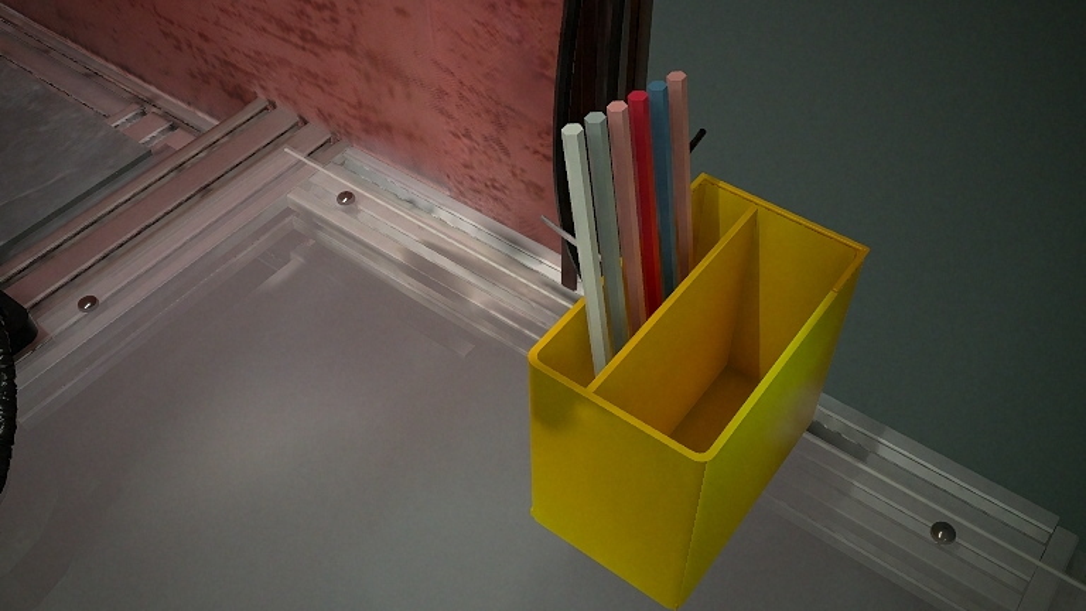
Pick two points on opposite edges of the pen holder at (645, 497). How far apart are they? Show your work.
Real span ≈ 17.2 cm
Edge pixels: (563, 538), (792, 213)
Span in the image = √((792 − 563)² + (538 − 213)²) = 398 px
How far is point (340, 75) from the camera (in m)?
0.614
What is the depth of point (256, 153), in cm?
65.9
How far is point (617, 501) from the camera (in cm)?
40.4
